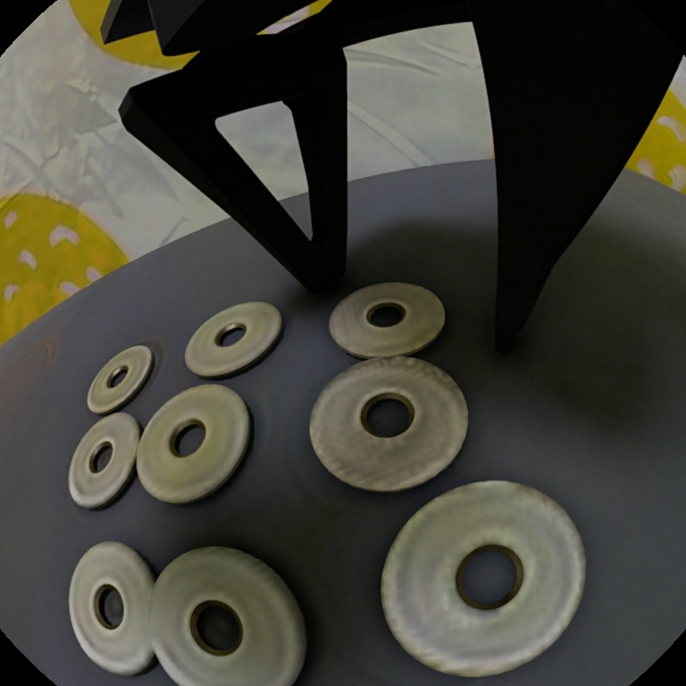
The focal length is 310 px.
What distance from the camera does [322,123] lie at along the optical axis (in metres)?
0.074

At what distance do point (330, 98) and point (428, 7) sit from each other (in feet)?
0.140

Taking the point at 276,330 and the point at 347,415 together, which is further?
the point at 276,330

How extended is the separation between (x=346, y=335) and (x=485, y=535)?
55mm

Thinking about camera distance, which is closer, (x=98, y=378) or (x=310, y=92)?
(x=310, y=92)

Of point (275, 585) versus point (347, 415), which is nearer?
point (275, 585)

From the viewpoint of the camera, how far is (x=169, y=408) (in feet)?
0.229

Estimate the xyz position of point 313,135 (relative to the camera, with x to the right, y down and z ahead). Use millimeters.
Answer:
(-9, -62, 77)

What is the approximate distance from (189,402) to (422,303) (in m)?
0.066

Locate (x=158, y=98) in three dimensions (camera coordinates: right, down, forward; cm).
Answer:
(-3.8, -5.0, 4.1)

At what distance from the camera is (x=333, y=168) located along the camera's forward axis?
8.1 cm

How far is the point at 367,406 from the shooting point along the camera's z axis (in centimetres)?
6.0

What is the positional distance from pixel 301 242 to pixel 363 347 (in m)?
0.035

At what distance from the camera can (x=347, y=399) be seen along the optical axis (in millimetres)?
62

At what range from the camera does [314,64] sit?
6.2 centimetres

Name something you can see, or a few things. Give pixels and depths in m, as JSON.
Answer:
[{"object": "washer", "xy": [355, 313], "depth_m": 0.082}]

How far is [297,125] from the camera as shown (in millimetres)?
80

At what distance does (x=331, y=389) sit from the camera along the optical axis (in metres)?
0.065
